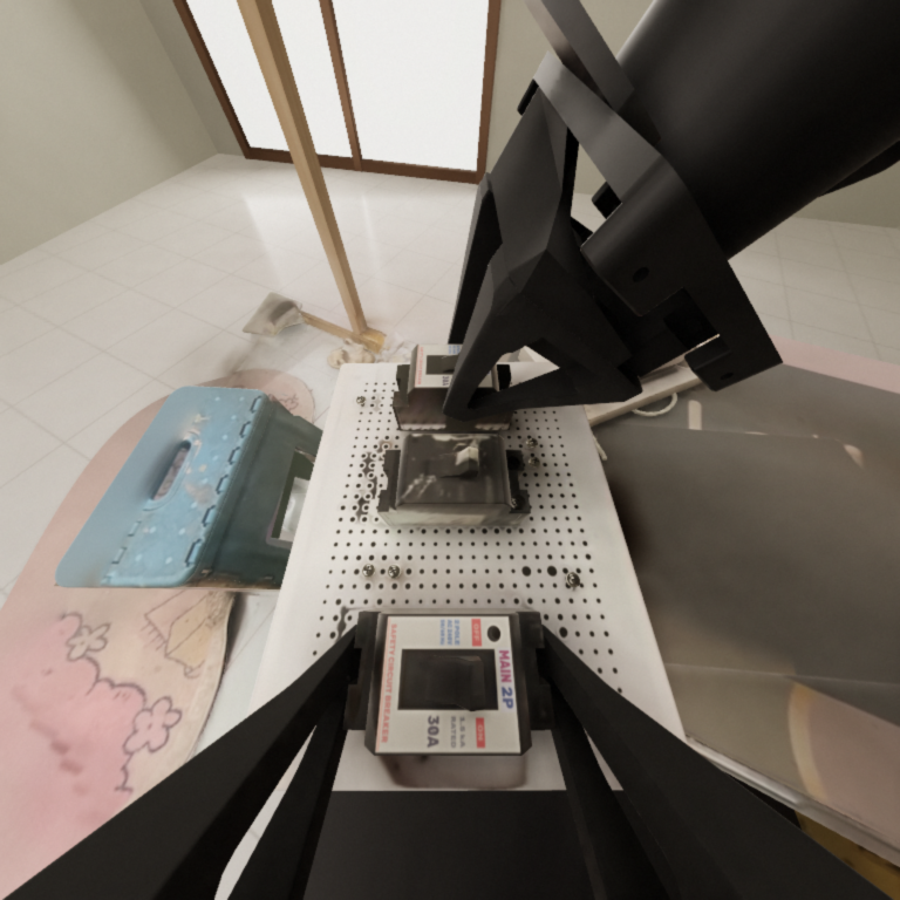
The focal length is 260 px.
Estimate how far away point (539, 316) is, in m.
0.066
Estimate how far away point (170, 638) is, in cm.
59.5
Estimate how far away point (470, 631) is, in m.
0.079
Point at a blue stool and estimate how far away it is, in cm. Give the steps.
Position in the image: (199, 469)
Opposite edges: (165, 589), (220, 387)
Span in the image = sqrt((220 - 165)^2 + (589 - 387)^2) = 209 px
Physical span: about 26.0 cm
Depth = focal length * physical span / span in the image = 260 * 26.0 / 209 = 32.3 cm
